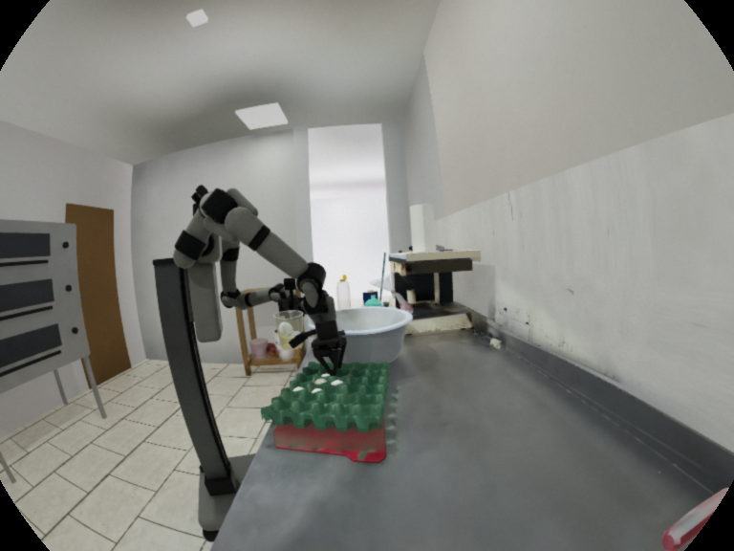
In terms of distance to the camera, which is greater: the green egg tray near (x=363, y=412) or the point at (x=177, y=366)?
the point at (x=177, y=366)
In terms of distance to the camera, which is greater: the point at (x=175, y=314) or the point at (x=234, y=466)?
the point at (x=234, y=466)
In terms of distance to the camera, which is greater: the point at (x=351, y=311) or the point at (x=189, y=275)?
the point at (x=351, y=311)
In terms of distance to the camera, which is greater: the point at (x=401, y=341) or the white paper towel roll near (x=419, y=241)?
the white paper towel roll near (x=419, y=241)
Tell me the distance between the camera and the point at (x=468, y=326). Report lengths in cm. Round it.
132 cm
